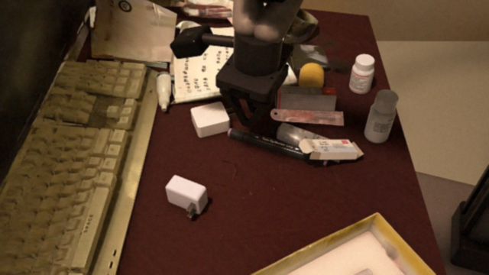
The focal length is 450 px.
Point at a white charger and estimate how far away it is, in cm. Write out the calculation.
Position in the image: (181, 193)
Opposite edges: (169, 181), (203, 207)
Apparent size = √((203 - 169)² + (207 - 181)²) = 43 px
Real size ≈ 5.4 cm
Depth = focal length · real size / apparent size = 450 · 5.4 / 43 = 56.5 cm
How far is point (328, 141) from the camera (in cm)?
63.4
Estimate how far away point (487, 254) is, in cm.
111.4
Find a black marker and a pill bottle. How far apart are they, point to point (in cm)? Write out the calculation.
Black marker: at (249, 136), depth ≈ 65.0 cm
Pill bottle: at (381, 109), depth ≈ 61.5 cm
Gap across the image ≈ 18.3 cm
Depth gap = 65.0 - 61.5 = 3.5 cm
Distance = √(gap across the image² + depth gap²) = √(18.3² + 3.5²) = 18.6 cm
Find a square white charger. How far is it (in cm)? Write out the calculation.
Position in the image: (203, 119)
Opposite edges: (210, 104), (218, 133)
Apparent size = √((218 - 210)² + (133 - 104)²) = 30 px
Real size ≈ 4.7 cm
Depth = focal length · real size / apparent size = 450 · 4.7 / 30 = 70.5 cm
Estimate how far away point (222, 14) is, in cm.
85.3
